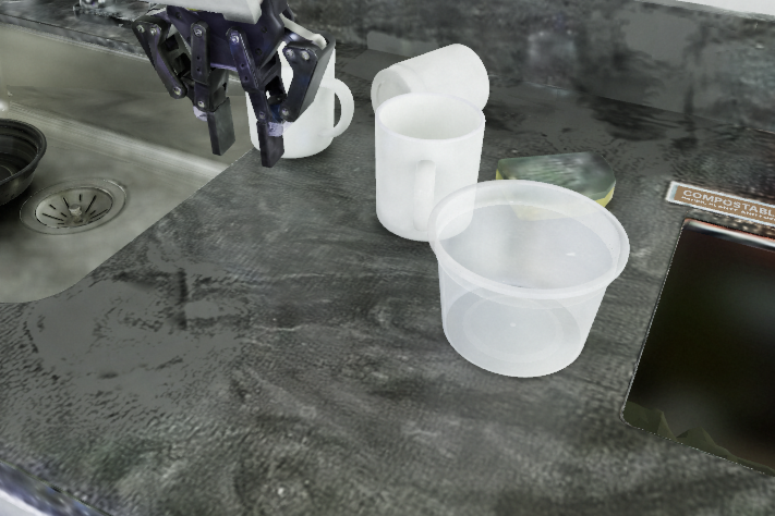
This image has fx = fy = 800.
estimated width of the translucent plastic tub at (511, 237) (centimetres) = 9.9
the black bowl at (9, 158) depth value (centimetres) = 98.1
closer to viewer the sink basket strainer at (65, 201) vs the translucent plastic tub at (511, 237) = translucent plastic tub
